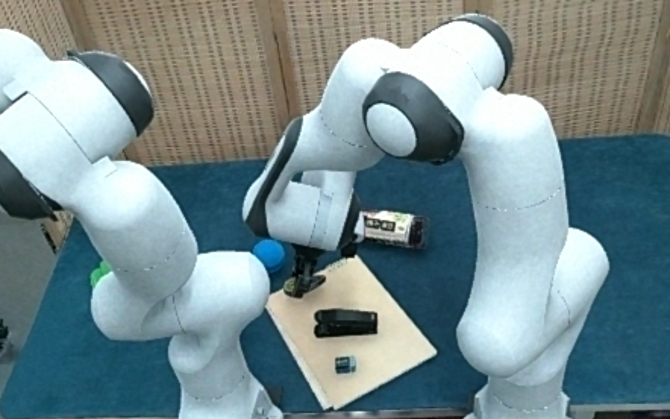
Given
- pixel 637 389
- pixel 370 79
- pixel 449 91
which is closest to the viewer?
pixel 449 91

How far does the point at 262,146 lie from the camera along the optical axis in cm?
214.1

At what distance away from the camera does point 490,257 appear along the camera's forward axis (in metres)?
0.922

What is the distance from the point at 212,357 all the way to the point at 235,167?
0.781m

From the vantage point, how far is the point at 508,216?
2.848ft

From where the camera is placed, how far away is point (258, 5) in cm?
183.7

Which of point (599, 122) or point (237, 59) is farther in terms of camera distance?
point (599, 122)

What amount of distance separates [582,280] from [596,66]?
1.153 meters

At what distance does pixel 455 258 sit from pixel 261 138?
808mm

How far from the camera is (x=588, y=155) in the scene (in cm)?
170.2

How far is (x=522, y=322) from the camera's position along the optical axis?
0.919m

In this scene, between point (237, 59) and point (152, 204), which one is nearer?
point (152, 204)

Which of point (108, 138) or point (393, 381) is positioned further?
point (393, 381)

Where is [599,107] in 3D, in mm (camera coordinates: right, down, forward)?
(722, -278, 2065)

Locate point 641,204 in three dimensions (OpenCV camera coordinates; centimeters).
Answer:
(64.4, -1.1, 157.4)

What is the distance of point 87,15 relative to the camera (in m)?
1.887

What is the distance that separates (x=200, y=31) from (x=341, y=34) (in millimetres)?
351

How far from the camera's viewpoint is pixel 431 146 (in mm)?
824

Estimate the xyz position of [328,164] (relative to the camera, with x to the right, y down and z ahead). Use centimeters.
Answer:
(-0.9, -6.1, 103.0)

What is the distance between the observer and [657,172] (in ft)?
5.373

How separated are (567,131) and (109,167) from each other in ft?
5.141

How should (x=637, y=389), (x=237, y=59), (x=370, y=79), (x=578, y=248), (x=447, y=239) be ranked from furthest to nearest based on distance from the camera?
(x=237, y=59)
(x=447, y=239)
(x=637, y=389)
(x=578, y=248)
(x=370, y=79)

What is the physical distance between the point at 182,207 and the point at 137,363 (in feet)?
1.421
